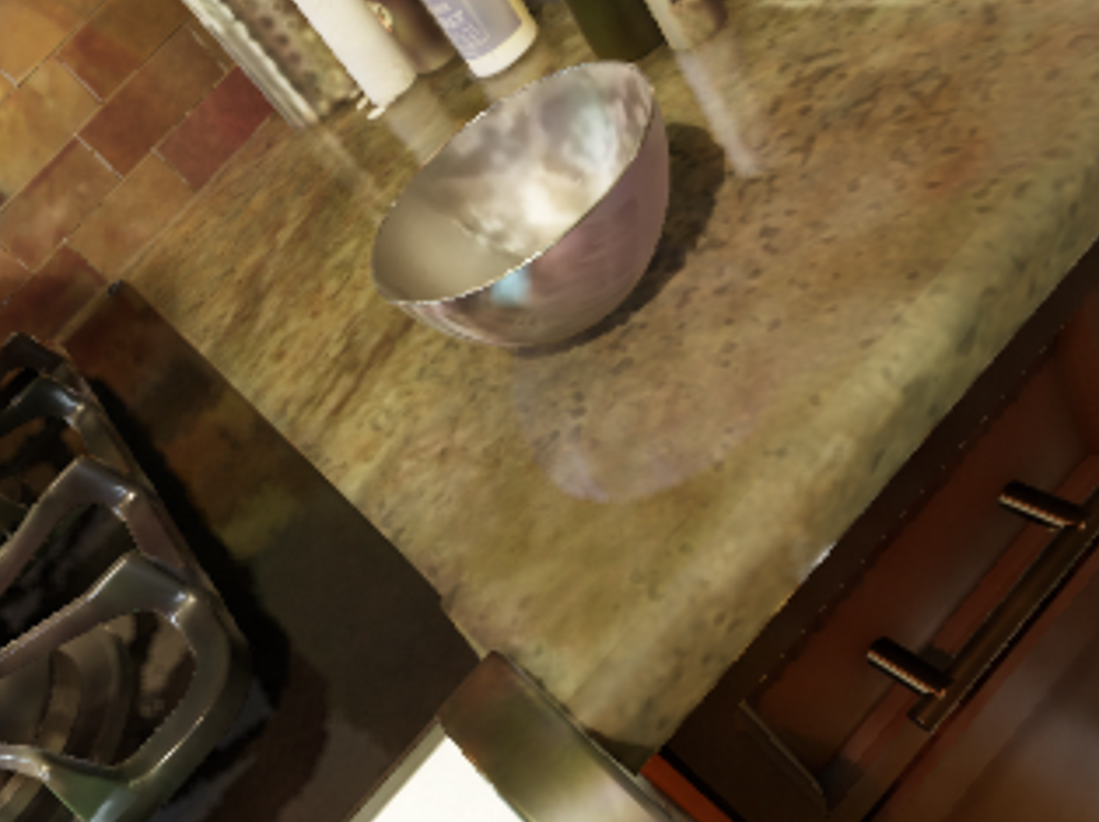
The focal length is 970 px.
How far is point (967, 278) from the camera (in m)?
0.28
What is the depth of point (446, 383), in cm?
40.5
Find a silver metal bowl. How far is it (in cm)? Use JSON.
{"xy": [449, 253], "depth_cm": 40.5}
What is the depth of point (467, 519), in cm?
34.4
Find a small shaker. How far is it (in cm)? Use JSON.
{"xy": [684, 12], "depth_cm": 43.7}
